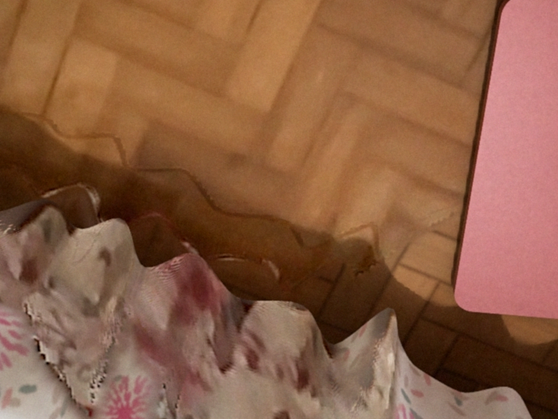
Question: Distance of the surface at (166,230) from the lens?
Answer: 1.39 m from the camera.

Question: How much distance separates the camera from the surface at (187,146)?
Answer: 1.33 m or so.

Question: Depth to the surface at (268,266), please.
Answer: Roughly 1.41 m from the viewpoint.

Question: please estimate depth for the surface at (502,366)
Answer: Roughly 1.47 m.

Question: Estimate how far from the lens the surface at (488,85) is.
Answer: Depth: 1.24 m.

